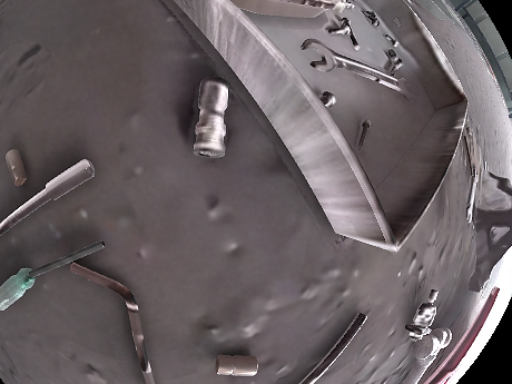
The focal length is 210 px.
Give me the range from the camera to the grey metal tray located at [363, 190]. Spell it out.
seventy-seven millimetres
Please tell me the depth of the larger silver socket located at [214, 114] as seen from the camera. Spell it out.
one hundred nine millimetres
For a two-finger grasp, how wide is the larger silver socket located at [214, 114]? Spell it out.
thirteen millimetres
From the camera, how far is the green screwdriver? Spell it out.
seventy-nine millimetres
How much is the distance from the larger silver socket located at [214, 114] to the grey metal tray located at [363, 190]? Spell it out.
eighty-three millimetres
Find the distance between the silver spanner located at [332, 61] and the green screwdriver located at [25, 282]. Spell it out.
two hundred seventy-nine millimetres
